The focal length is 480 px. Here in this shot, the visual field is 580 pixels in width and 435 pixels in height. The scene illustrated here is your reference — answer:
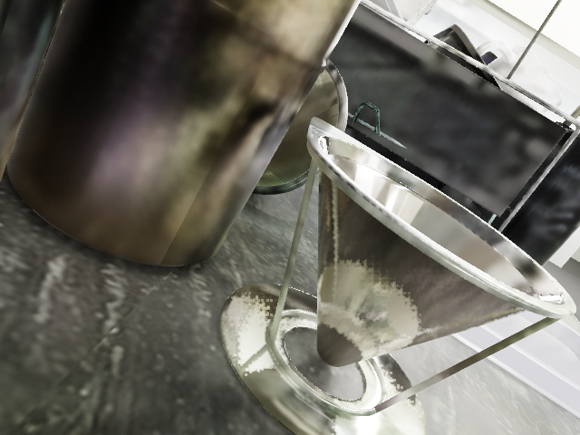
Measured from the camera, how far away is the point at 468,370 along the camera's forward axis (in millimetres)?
277

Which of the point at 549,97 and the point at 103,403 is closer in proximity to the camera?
the point at 103,403

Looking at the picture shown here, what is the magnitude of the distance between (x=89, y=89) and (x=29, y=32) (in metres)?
0.04

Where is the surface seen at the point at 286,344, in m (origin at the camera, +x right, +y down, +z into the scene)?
(-0.001, 0.054, 0.202)

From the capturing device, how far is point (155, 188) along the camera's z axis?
0.18 metres

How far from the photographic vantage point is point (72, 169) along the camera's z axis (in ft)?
0.57

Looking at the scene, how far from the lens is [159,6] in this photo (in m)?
0.15

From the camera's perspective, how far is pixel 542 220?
0.45m

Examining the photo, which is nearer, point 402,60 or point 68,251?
point 68,251

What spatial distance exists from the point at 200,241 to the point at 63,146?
0.06m

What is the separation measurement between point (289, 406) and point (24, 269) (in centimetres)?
10.1

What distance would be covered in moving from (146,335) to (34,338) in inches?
1.39

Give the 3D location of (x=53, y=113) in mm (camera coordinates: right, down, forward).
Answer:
(-86, -38, 174)

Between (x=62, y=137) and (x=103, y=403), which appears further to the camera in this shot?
(x=62, y=137)

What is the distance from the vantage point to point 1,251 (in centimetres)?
16.1

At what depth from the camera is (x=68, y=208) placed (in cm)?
17.9

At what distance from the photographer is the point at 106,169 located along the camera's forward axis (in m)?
0.17
